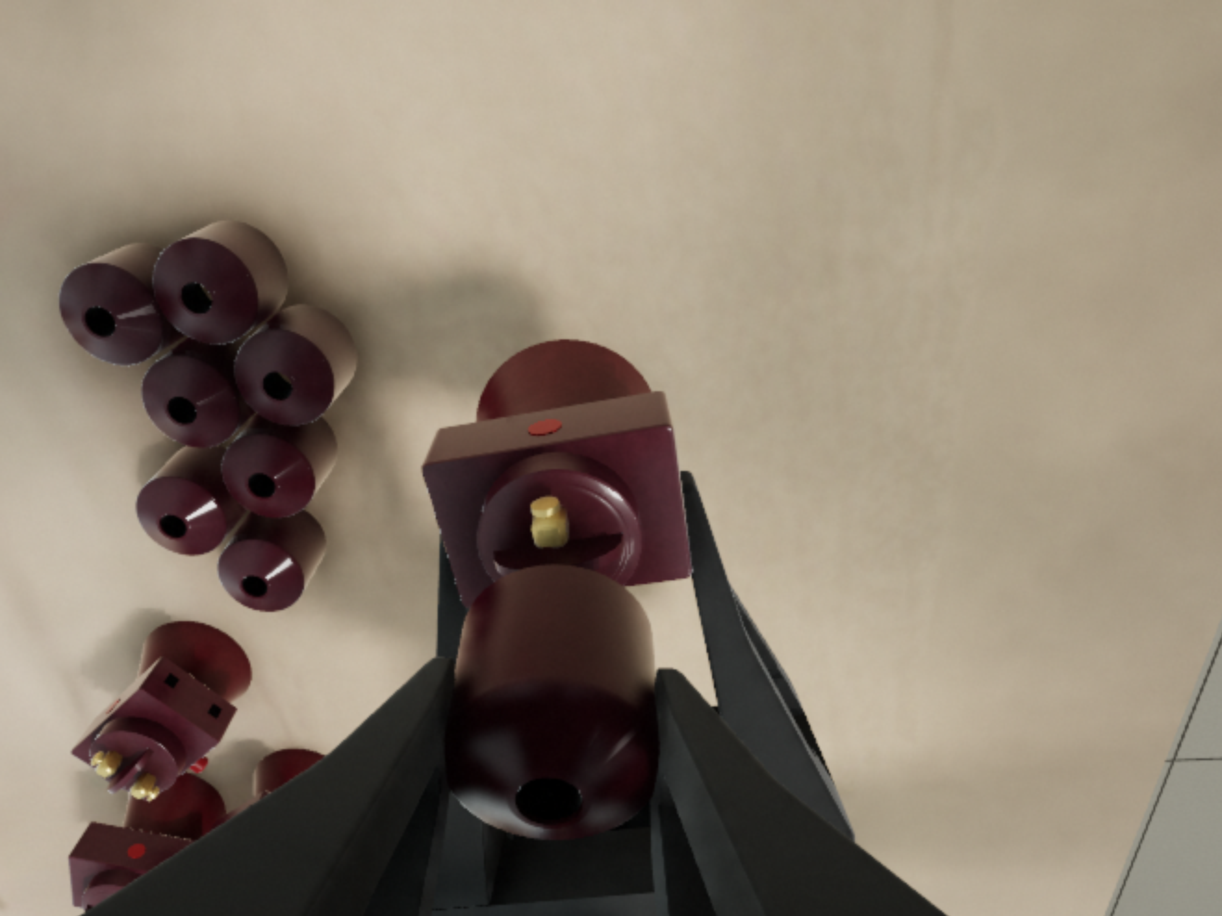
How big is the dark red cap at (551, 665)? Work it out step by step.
Physical size ≈ 3.8 cm
Edges: (551, 563), (551, 839)
Size in pixels = 839 - 563 = 276 px
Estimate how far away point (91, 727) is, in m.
0.29
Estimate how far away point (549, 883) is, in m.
0.17
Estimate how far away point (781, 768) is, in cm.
15.6
